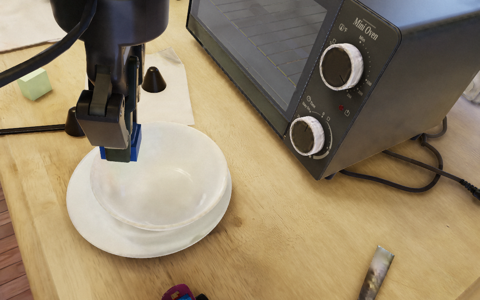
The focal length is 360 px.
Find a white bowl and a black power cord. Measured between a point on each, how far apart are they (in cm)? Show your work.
White bowl: at (166, 196), depth ≈ 39.2 cm
Black power cord: at (439, 158), depth ≈ 48.1 cm
Offset in the image plane ≈ 35.4 cm
Depth offset = 48.1 - 39.2 = 8.9 cm
Total distance = √(offset in the image plane² + depth offset²) = √(35.4² + 8.9²) = 36.5 cm
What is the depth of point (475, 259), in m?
0.39
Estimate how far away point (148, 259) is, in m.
0.35
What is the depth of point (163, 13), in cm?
23.4
